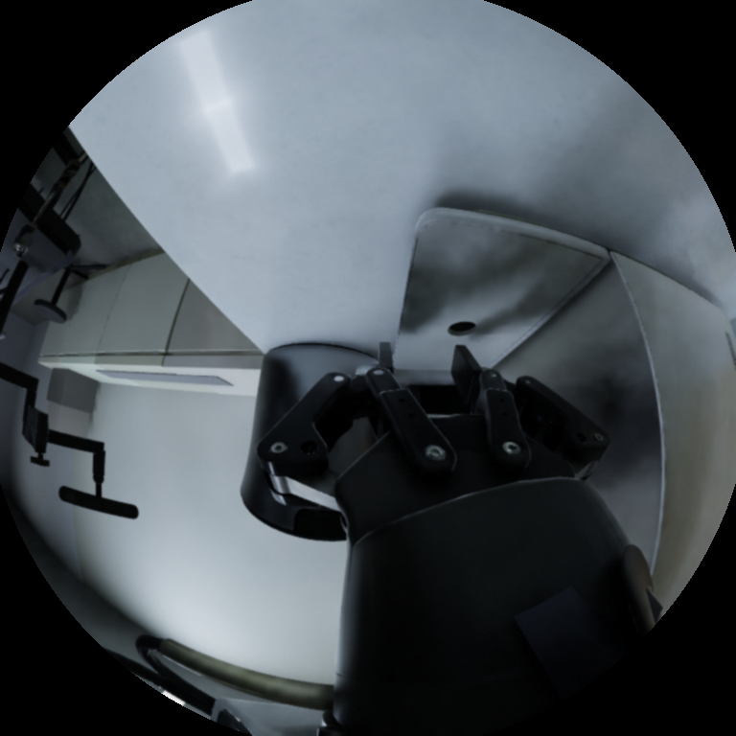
- What's the distance from my viewpoint to the drip tray at <576, 241> (centimeters)?
- Maybe 8.2 cm.
- I need to know which of the spot at <296, 414> and the spot at <288, 352> is farther from the camera.
- The farther one is the spot at <288, 352>.
- Which is at a greater distance from the camera, the black bin at <311, 529> or the spot at <97, 370>?
- I'd go with the spot at <97, 370>.
- Check: the spot at <493, 322> nearer than 8.1 cm to camera?
- No.
- Range to the spot at <589, 260> (centimeters)?
- About 8.5 cm.
- What is the distance between the camera and the spot at <138, 527> (centimeters)?
- Approximately 98.8 cm.
- In this picture, how far from the camera is the spot at <382, 225> (centimeters)?
- 11.5 cm, roughly.
